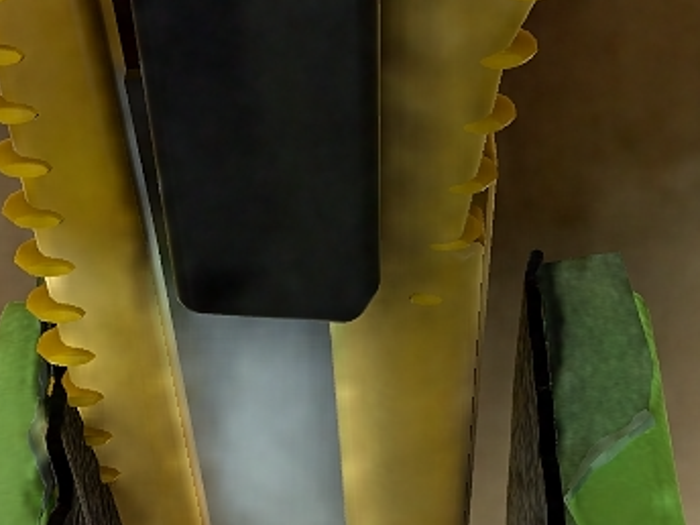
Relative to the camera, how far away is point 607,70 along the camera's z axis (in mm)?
111

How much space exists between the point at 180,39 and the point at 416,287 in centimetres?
2.3

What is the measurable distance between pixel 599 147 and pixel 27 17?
5.6 cm

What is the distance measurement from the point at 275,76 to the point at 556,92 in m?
0.05

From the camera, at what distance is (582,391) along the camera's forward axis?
0.290ft

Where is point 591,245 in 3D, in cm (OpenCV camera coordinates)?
(2.0, -0.1, 12.3)

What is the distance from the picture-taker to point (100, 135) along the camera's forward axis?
0.08 m

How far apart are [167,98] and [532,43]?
0.72 inches

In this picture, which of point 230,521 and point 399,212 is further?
point 230,521

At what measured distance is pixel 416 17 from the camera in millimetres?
71

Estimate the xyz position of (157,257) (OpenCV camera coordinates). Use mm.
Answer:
(-11, 0, 85)

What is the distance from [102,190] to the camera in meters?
0.08

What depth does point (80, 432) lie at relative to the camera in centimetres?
9.1

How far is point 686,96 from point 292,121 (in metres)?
0.05

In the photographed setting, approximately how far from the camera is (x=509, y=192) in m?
0.12

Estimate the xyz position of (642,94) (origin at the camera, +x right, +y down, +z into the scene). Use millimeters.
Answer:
(22, -13, 113)

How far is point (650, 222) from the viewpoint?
0.12 meters

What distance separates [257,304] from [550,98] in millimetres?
43

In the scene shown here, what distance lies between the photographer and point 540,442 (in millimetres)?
85

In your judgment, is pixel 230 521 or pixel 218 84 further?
pixel 230 521
